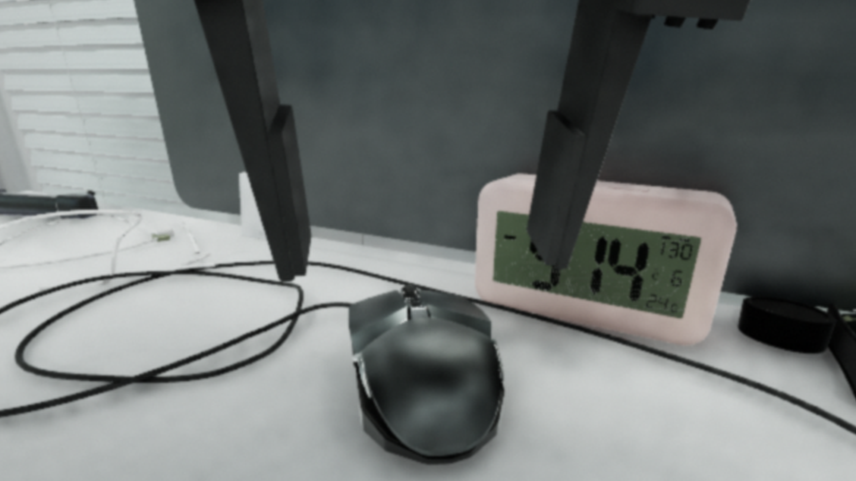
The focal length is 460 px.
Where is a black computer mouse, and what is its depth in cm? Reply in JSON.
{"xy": [415, 409], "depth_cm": 16.2}
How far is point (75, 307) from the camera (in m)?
0.27
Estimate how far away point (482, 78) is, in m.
0.29
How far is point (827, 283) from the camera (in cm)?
26.0
